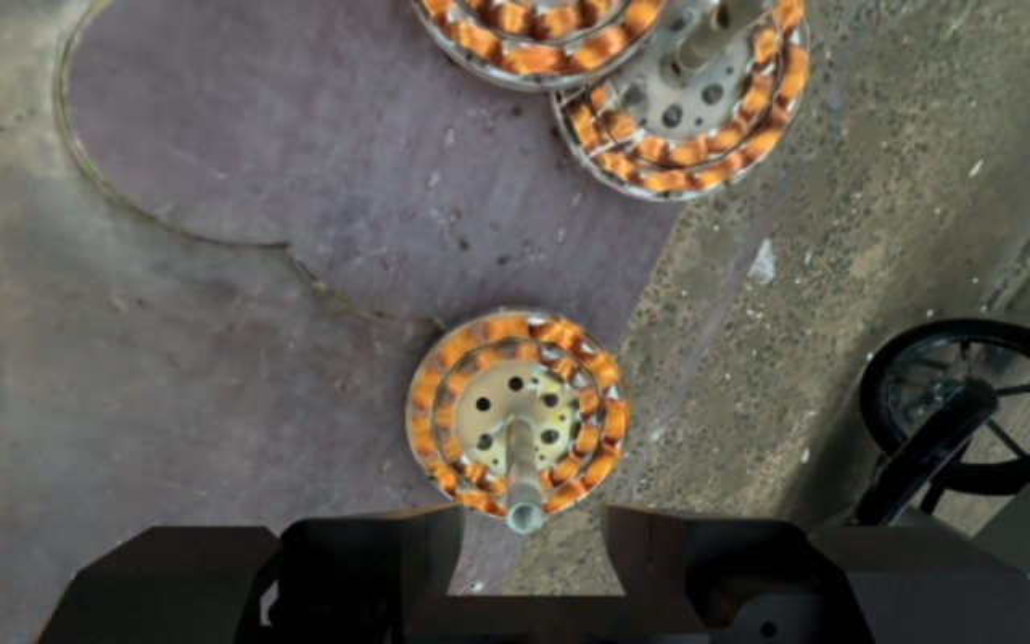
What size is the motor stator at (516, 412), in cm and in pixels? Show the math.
True span ≈ 12.2 cm
Endpoints: (439, 490), (593, 336)
Span in the image = √((593 - 439)² + (490 - 336)²) = 218 px
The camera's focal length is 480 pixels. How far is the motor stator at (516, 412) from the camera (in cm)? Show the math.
Distance from the camera = focal length · true span / span in the image = 480 · 12.2 / 218 = 26.9 cm
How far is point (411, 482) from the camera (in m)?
0.297
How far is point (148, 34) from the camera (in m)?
0.197
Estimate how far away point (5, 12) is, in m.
0.182
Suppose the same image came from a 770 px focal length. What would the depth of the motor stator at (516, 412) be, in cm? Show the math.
Distance from the camera = focal length · true span / span in the image = 770 · 12.2 / 218 = 43.1 cm
